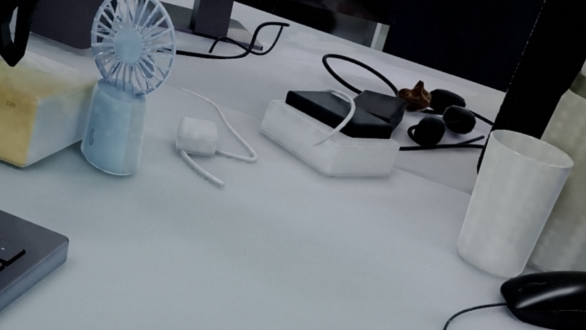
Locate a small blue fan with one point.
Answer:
[105,124]

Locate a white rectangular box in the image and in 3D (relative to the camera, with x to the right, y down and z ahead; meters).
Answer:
[345, 148], at (0.048, -0.015, 0.736)

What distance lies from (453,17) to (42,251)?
0.690 metres

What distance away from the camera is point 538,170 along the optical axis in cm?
59.8

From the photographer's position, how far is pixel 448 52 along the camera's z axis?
1.016 m

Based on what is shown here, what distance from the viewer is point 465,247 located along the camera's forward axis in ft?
2.119

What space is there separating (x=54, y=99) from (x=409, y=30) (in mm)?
573

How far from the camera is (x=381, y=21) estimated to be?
46.31 inches

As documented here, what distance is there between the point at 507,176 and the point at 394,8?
1.995ft

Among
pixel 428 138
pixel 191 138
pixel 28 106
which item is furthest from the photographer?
pixel 428 138

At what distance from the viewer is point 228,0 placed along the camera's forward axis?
1.104 metres

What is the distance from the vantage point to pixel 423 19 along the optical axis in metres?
1.026

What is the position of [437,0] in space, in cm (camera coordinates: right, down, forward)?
(17.9, -20.3, 101.3)

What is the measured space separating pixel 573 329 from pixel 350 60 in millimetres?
622

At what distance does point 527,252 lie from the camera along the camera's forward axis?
24.96 inches

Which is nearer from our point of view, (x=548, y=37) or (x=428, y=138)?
(x=548, y=37)

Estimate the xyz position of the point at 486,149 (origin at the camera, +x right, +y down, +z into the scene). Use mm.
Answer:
(151, -12, 636)

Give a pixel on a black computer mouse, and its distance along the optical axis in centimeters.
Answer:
(551, 294), 57.7 centimeters

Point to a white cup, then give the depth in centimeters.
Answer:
[519, 178], 60.4 centimeters

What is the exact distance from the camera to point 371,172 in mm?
769

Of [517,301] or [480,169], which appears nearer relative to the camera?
[517,301]
